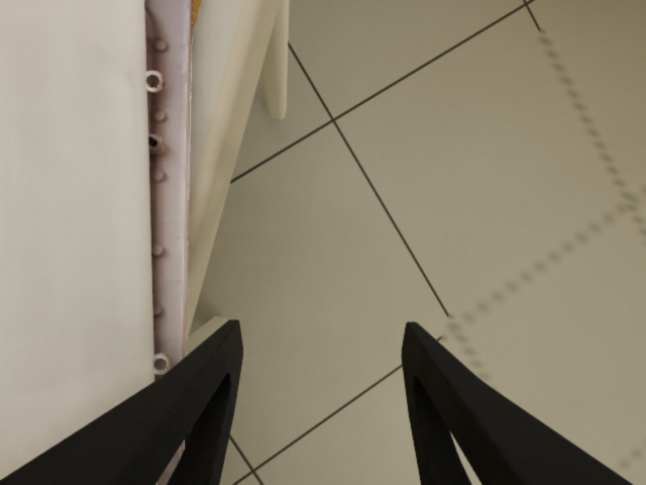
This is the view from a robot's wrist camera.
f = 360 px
The range from the camera to the spot at pixel (58, 32) is 109 mm.
Relative to where the gripper currently aims, the spot at pixel (76, 157) lies 76 mm left and 46 mm up.
The arm's lateral step to align the jaws with the spot at pixel (158, 1) is 56 mm left.
In the photo, the spot at pixel (58, 32) is found to the left of the gripper.
